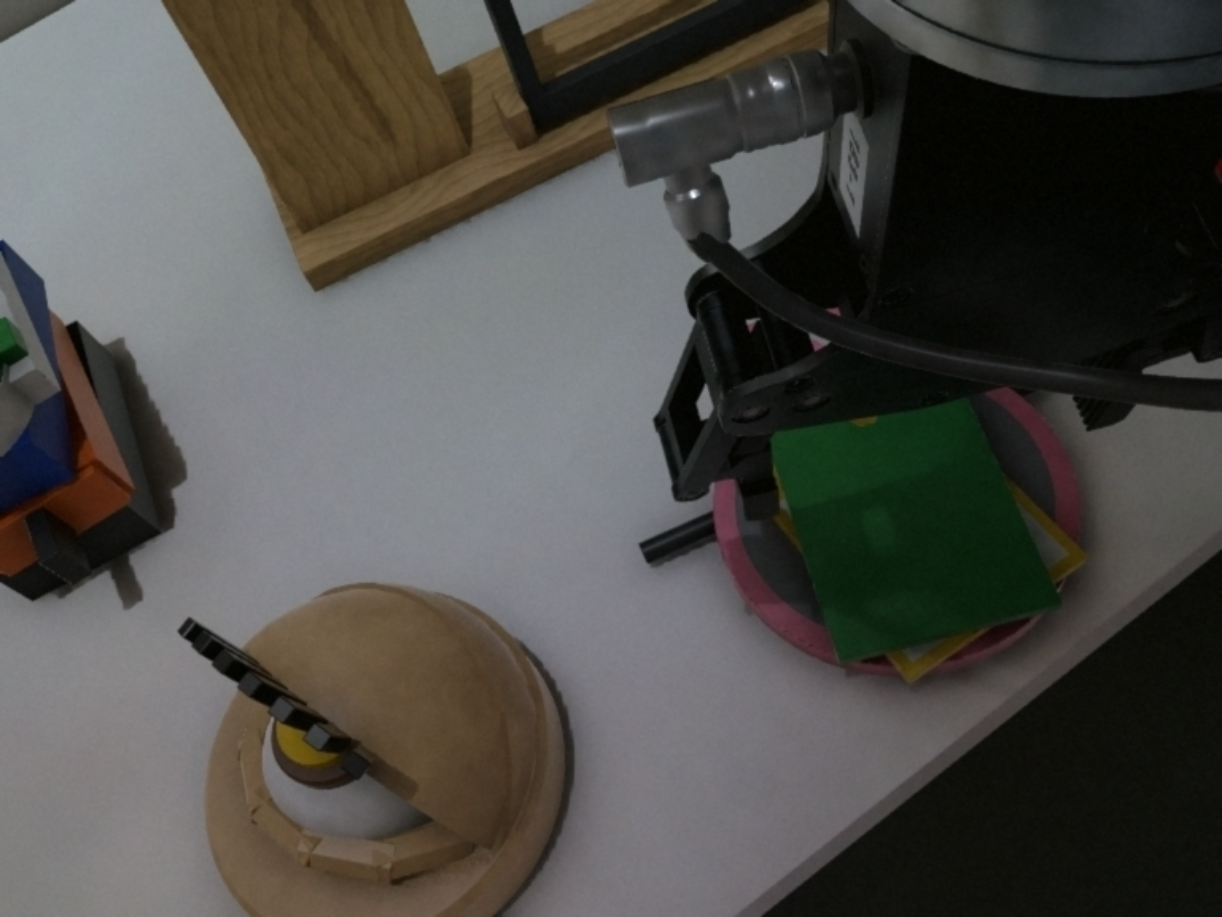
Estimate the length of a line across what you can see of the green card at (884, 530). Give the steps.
True size: about 5.4 cm
Opposite edges: (803, 558), (1010, 489)
Apparent size = sqrt((1010 - 803)^2 + (558 - 489)^2) = 218 px
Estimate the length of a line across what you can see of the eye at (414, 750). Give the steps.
True size: about 8.9 cm
Opposite edges: (205, 781), (561, 729)
Apparent size = sqrt((561 - 205)^2 + (781 - 729)^2) = 360 px
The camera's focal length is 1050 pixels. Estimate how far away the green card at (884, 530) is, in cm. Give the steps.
Depth = focal length * true size / apparent size = 1050 * 5.4 / 218 = 26.0 cm
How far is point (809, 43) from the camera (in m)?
0.377
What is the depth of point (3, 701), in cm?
30.9
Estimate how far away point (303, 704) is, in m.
0.219
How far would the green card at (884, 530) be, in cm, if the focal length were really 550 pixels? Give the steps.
Depth = focal length * true size / apparent size = 550 * 5.4 / 218 = 13.6 cm
